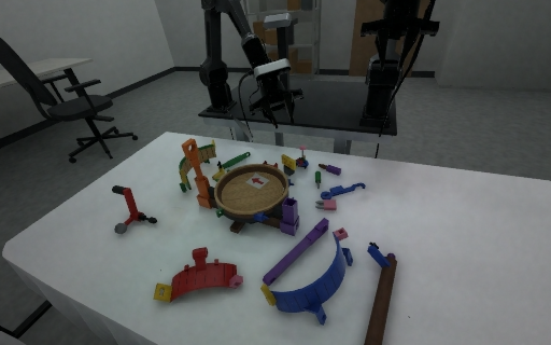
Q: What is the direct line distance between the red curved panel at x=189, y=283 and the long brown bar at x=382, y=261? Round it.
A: around 38 centimetres
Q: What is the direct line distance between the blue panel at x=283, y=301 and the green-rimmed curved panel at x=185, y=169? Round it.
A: around 50 centimetres
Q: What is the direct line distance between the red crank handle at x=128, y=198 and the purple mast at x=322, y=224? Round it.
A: around 49 centimetres
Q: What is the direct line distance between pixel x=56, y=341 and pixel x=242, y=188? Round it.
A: around 126 centimetres
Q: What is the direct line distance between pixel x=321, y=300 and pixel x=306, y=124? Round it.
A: around 57 centimetres
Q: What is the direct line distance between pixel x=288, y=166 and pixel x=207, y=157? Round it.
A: around 29 centimetres
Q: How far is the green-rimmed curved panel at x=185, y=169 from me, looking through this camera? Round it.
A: around 75 centimetres
